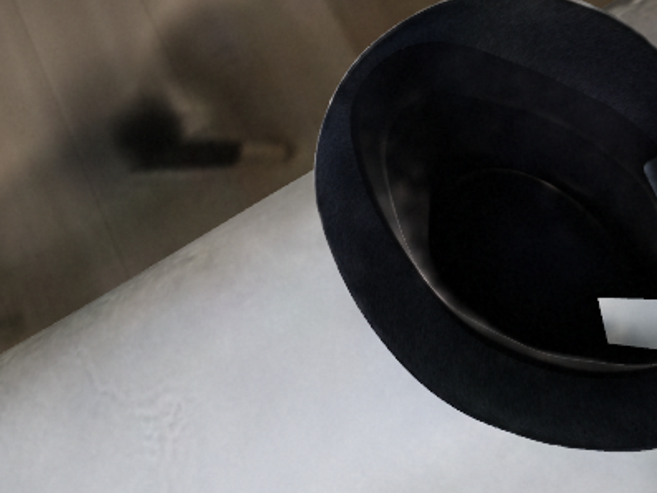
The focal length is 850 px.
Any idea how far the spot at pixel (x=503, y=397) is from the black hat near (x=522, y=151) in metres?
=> 0.181
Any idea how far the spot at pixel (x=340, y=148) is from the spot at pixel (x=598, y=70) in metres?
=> 0.147
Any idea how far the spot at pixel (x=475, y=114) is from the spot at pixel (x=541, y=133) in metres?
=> 0.042
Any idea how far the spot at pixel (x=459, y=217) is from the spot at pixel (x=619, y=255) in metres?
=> 0.104
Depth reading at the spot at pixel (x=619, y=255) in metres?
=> 0.513
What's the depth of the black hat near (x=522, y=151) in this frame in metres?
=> 0.535
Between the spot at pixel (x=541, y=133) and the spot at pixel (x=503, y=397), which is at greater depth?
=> spot at pixel (x=541, y=133)
